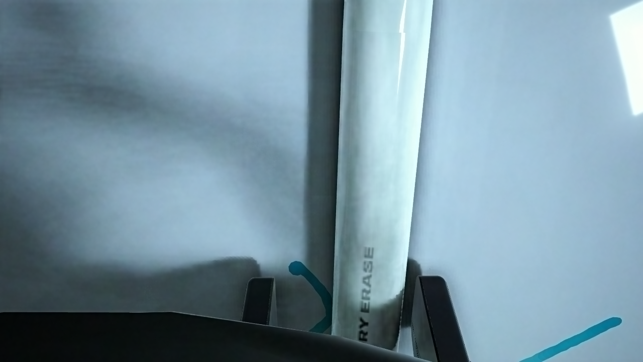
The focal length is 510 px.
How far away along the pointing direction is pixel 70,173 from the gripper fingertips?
12 mm.
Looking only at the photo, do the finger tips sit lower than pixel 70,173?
Yes.
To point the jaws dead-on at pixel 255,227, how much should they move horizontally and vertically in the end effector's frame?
24 mm left / 18 mm up.
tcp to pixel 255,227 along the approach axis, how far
8 mm.
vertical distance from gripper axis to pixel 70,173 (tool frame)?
33 mm up.
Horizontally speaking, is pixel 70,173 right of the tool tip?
No.
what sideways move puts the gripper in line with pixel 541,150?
48 mm right.
